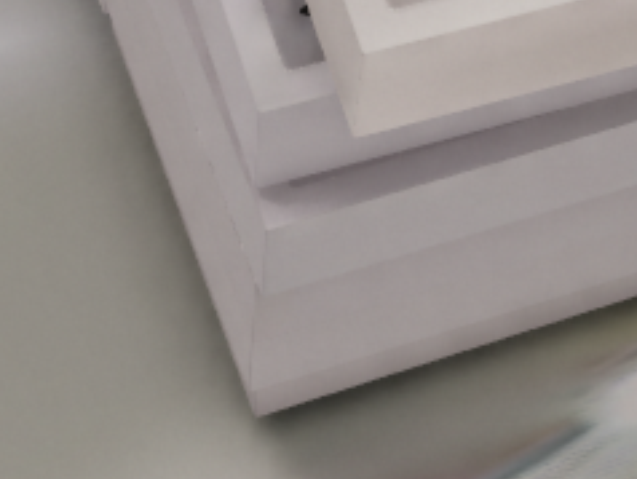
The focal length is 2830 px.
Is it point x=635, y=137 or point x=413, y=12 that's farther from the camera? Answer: point x=635, y=137
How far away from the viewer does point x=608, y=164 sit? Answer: 26.8 in
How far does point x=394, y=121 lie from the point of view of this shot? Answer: 24.1 in
